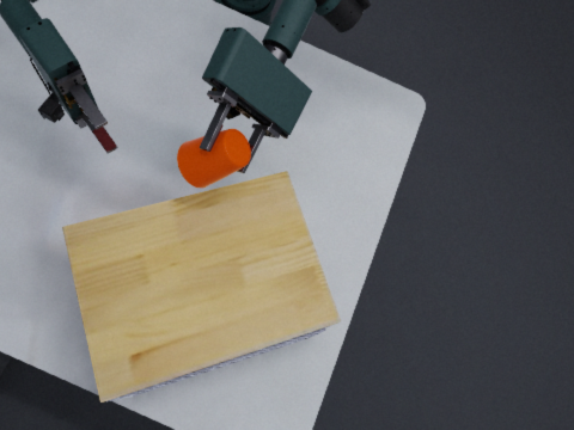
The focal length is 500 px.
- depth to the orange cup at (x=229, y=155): 65cm
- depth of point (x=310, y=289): 78cm
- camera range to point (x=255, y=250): 79cm
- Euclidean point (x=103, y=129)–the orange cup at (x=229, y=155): 23cm
